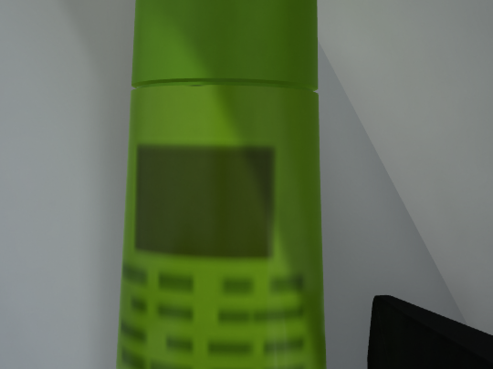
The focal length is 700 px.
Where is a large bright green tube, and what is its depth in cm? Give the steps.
Position in the image: (229, 240)
Edge pixels: (123, 229), (321, 229)
Size in pixels = 321 − 123 = 198 px
Real size ≈ 2.9 cm
Depth = focal length × real size ÷ size in pixels = 700 × 2.9 ÷ 198 = 10.3 cm
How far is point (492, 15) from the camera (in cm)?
8.0
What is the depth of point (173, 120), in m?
0.10
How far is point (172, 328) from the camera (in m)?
0.10
